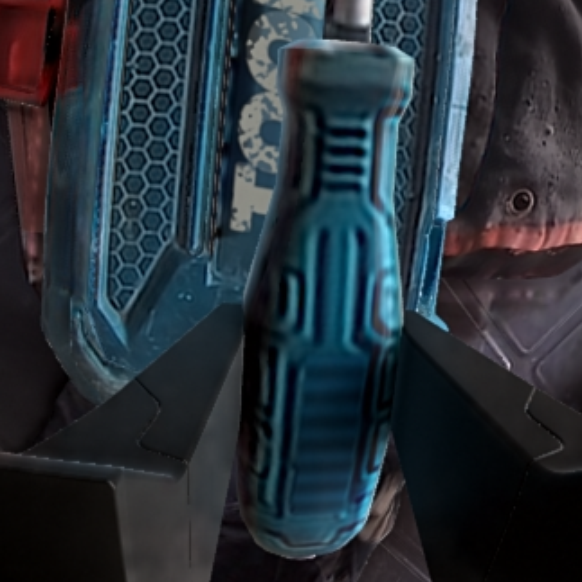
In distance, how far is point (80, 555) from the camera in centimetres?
4.1

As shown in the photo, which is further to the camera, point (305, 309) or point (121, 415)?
point (305, 309)

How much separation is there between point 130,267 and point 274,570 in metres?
0.175

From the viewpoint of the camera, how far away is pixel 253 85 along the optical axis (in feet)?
0.596

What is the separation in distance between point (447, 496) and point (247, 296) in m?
0.043

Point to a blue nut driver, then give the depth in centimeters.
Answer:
(345,116), 8.8 centimeters

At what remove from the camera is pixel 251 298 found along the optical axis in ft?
0.331

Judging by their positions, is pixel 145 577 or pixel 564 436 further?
pixel 564 436

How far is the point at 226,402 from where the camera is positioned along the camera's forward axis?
0.085m

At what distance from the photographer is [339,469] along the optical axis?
0.104 m

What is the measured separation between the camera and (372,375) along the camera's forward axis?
99mm

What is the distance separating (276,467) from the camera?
0.336ft

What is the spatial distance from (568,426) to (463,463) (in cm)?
1.4

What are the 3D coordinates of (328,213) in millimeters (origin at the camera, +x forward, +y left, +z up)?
(92, -5, 11)

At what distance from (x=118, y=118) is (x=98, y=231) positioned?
0.107 ft

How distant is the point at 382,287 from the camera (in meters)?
0.096

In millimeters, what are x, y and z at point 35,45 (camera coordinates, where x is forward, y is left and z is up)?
(211, 91, 84)

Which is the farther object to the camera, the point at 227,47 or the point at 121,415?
the point at 227,47
